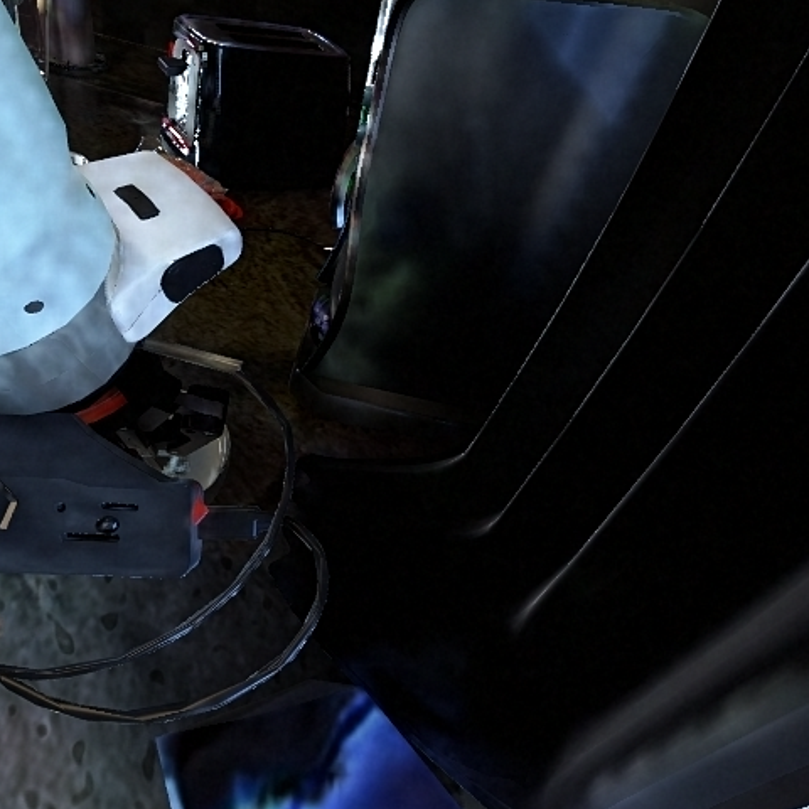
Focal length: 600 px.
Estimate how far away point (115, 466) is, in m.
0.223
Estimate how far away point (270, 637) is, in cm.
38.9
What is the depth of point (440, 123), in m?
0.390
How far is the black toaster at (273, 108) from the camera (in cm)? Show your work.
Real size: about 26.0 cm
Opposite edges: (165, 98), (346, 116)
Apparent size = sqrt((346 - 165)^2 + (116 - 98)^2) = 182 px
Distance from the camera = focal length * real size / apparent size = 600 * 26.0 / 182 = 85.7 cm
